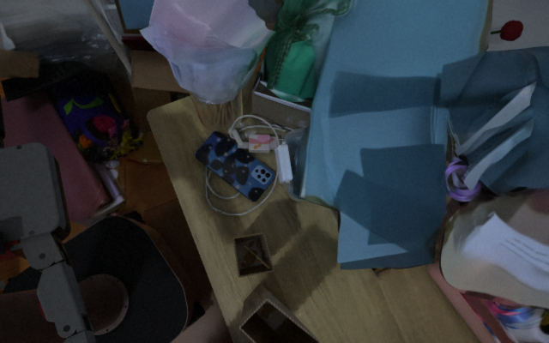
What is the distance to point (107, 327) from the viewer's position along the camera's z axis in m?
1.13

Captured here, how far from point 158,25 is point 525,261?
2.332 feet

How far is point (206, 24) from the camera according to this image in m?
0.43

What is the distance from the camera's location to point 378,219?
0.64 meters

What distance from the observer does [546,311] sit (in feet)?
2.05

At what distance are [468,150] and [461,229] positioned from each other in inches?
5.75

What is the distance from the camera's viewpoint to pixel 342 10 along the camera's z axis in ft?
2.13

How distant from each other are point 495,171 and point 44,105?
5.129 ft

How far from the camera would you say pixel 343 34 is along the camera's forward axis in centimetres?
67.5

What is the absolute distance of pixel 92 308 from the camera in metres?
0.93

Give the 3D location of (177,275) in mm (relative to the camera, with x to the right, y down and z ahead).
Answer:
(-338, 365, 1211)

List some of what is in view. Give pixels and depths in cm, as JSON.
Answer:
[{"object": "light brown cardboard box", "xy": [279, 324], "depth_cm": 69.4}, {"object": "blue phone", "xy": [225, 163], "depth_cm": 75.0}, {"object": "white plastic adapter", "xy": [286, 173], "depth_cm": 64.1}]

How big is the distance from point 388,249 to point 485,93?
0.33 meters

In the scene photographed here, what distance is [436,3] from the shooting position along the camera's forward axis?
63.6 cm

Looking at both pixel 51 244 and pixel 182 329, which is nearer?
pixel 51 244

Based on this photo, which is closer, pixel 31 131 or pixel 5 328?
pixel 5 328

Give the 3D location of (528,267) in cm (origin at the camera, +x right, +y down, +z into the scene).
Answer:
(44.3, 16.6, 60.2)
